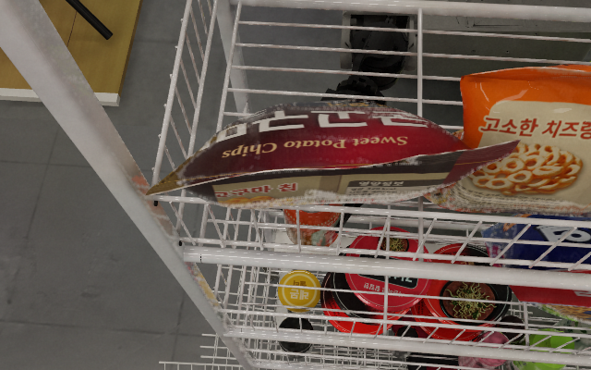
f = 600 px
What's the distance from my viewpoint to the snack rack at (50, 72)? A rough figure will do.

Approximately 23 cm.

What's the distance from my viewpoint to the dark red snack bag at (425, 158)? A rough figure will do.

Approximately 26 cm.

What's the distance from my viewpoint to the surface at (119, 10)? A rough figure will do.

Approximately 171 cm.

What's the distance from my viewpoint to the surface at (368, 299)? A rough figure will do.

Approximately 78 cm.

What's the distance from my viewpoint to the surface at (552, 56)? A rough figure will do.

Approximately 144 cm.

What's the distance from my viewpoint to the surface at (129, 96)? A rough figure will do.

Approximately 161 cm.

Which is the far one, the surface at (22, 13) or the surface at (398, 60)?

The surface at (398, 60).

the depth at the surface at (147, 252)? A rough figure will do.

Approximately 142 cm.

